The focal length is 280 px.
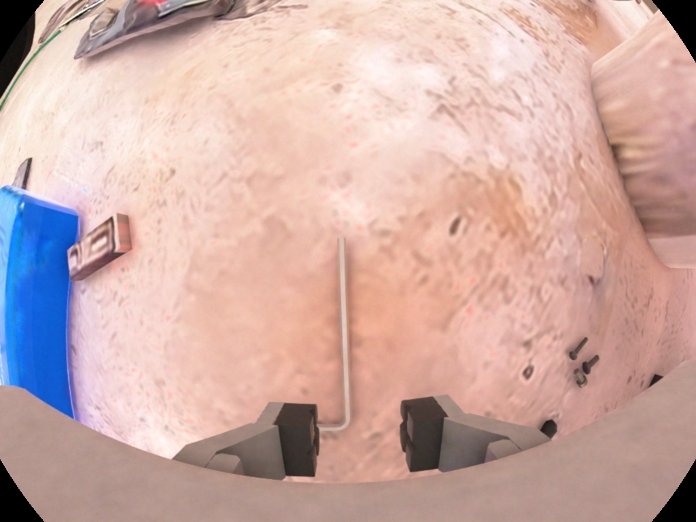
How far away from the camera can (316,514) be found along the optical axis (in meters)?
0.022

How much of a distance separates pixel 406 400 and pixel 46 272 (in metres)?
0.244

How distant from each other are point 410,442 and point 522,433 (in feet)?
0.106

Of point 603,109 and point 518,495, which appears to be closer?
point 518,495

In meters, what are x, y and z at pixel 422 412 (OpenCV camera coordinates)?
(0.020, 0.041, 0.065)

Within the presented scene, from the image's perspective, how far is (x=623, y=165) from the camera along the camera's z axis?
0.446 feet

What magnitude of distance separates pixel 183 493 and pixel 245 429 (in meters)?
0.036

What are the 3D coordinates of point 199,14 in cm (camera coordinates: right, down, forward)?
(-15.5, -25.7, 17.5)

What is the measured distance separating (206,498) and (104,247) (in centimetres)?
17.8

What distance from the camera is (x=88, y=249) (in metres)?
0.129

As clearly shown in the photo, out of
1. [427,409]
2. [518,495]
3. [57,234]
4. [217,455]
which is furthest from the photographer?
[57,234]

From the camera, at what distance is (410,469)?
59 mm

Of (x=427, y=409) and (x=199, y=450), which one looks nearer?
(x=199, y=450)

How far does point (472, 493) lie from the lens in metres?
0.023

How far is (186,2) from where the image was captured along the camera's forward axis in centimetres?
15.1

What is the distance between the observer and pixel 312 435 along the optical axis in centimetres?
6.2

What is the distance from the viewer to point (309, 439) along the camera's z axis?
6.0 centimetres
